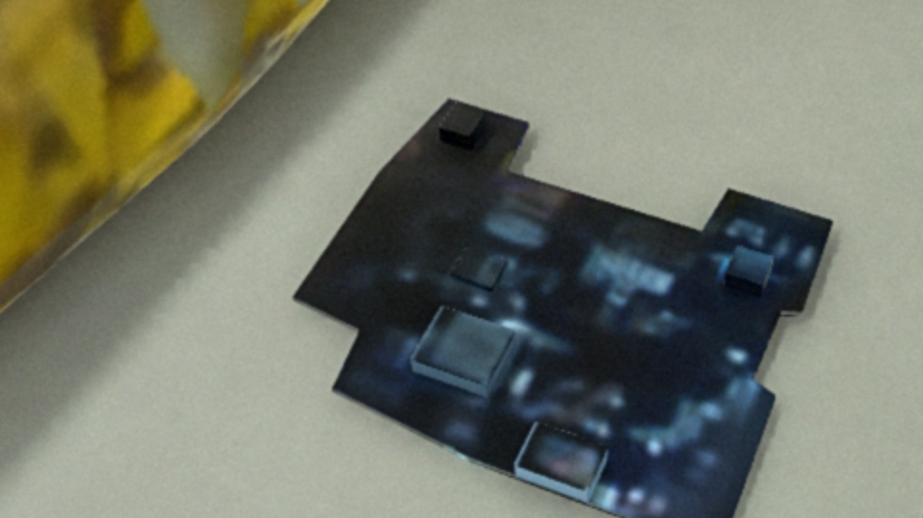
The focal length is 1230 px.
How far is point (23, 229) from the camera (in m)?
0.145
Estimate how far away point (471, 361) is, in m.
0.146
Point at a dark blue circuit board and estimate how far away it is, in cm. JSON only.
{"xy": [446, 281], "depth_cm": 15.8}
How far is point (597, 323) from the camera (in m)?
0.154
